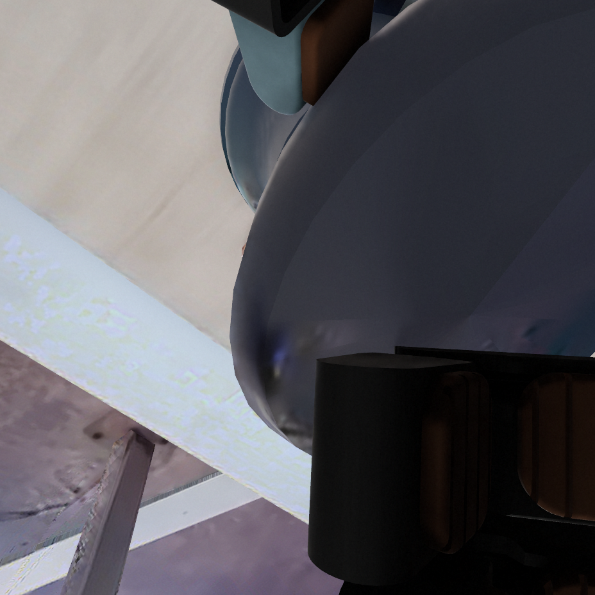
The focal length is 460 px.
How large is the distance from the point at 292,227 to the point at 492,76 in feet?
0.115

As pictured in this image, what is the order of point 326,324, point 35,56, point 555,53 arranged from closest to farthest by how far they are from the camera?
point 555,53 < point 326,324 < point 35,56

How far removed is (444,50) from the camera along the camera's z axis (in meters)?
0.062

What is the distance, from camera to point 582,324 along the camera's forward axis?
8.1 centimetres

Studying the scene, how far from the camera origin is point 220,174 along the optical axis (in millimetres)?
241

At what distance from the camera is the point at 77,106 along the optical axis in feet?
0.722

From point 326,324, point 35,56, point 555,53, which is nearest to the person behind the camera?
point 555,53

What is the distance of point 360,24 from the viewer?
0.082 metres

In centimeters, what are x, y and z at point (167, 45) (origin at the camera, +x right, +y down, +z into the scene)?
(-6.0, -11.7, 20.9)

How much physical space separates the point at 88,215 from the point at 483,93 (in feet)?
0.764

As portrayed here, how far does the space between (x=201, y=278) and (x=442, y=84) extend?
8.82 inches

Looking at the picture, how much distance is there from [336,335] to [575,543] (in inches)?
1.72

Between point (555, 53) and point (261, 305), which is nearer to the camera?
point (555, 53)

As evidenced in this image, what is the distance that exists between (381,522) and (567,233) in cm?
5.3

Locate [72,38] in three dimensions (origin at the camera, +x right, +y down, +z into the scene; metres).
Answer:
(-0.103, -0.118, 0.205)

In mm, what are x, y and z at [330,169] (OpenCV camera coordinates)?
(5, -20, 70)

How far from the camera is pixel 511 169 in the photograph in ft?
0.214

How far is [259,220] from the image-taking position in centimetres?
8.3

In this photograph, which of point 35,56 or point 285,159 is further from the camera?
point 35,56

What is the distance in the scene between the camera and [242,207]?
0.251 m

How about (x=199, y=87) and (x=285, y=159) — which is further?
(x=199, y=87)

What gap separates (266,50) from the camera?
8.0cm
